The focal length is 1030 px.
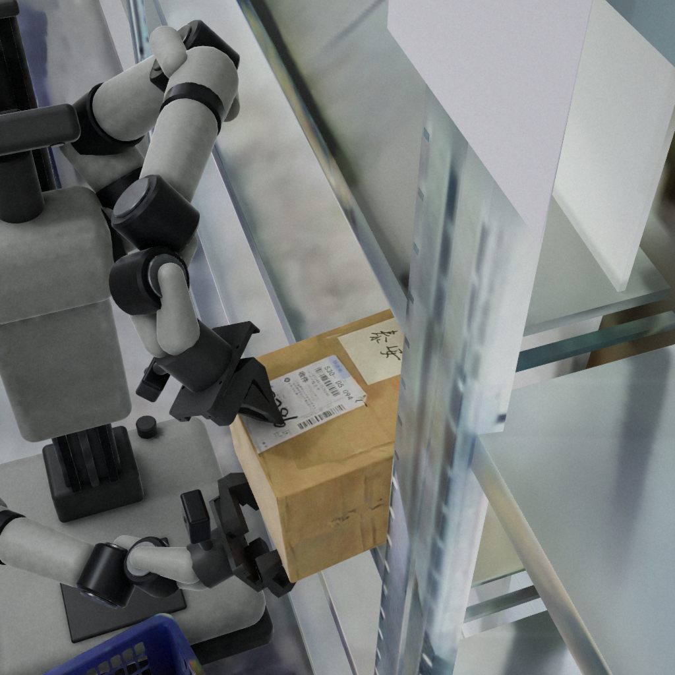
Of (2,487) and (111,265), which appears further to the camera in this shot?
(2,487)

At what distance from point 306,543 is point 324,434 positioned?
117 millimetres

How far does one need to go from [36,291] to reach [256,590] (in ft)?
1.541

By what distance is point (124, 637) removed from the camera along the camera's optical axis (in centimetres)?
166.4

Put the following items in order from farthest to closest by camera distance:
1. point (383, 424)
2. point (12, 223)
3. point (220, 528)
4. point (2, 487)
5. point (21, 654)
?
1. point (2, 487)
2. point (21, 654)
3. point (12, 223)
4. point (220, 528)
5. point (383, 424)

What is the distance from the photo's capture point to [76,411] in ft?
4.987

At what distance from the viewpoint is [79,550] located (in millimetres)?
1207

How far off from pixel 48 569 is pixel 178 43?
2.034 ft

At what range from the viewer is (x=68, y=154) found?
4.383ft

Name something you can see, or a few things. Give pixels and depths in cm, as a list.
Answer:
- blue plastic crate [165, 629]: 170.8 cm

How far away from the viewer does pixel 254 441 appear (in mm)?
1007

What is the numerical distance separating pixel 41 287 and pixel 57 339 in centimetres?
13.1

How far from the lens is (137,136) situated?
1.290 metres

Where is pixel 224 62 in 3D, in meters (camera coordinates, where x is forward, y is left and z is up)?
(1.072, 0.118, 0.286)

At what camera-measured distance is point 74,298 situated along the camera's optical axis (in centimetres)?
132.3

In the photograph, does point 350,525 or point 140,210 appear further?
point 350,525

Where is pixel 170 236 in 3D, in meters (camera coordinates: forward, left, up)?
(0.929, 0.151, 0.091)

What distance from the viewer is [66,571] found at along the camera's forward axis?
3.934ft
